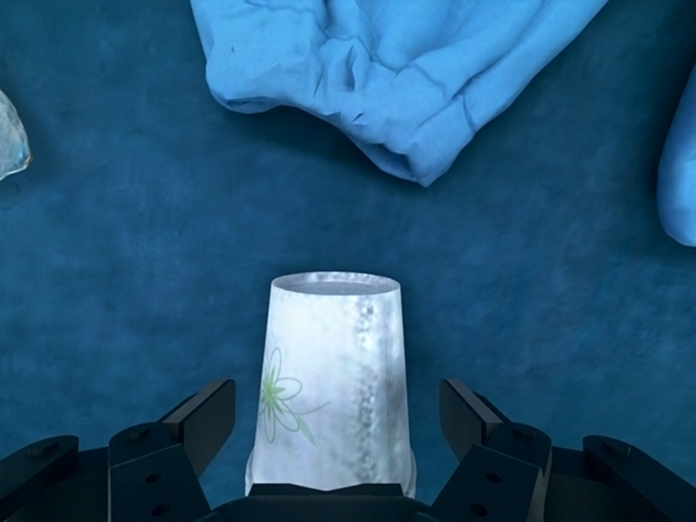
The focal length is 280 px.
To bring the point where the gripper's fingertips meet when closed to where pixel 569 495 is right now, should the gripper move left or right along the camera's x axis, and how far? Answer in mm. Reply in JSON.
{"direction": "right", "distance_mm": 56}

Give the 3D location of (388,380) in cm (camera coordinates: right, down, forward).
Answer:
(1.5, 4.3, 10.2)

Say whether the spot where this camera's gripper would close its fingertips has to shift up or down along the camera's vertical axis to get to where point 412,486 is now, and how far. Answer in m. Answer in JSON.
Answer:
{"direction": "down", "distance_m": 0.031}

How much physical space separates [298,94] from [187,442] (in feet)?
0.37

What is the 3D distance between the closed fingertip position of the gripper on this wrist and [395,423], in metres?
0.03

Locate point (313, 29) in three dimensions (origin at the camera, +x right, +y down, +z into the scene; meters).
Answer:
(-0.011, -0.074, 0.091)

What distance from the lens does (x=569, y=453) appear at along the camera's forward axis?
0.07 m

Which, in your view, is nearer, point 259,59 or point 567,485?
point 567,485

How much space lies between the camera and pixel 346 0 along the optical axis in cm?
9.7

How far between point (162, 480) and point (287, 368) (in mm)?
49

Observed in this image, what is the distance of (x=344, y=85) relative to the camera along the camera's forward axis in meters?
0.10

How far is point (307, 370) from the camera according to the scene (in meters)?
0.10

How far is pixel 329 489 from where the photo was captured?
0.310 feet

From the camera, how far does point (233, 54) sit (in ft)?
0.29

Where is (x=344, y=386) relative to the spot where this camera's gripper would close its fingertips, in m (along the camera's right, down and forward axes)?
(0.003, -0.017, -0.029)

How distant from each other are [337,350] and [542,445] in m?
0.06

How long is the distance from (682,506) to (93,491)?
12.1cm

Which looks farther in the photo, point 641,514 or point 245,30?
point 245,30

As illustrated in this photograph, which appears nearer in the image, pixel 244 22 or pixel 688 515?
pixel 688 515

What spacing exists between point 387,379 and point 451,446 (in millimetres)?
35

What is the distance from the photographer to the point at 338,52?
0.09m

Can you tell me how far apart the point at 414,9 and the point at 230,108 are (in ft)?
0.25

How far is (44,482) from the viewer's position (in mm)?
61

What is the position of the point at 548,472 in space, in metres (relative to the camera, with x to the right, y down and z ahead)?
(0.046, 0.048, 0.064)

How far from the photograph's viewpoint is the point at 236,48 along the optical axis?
0.09 m
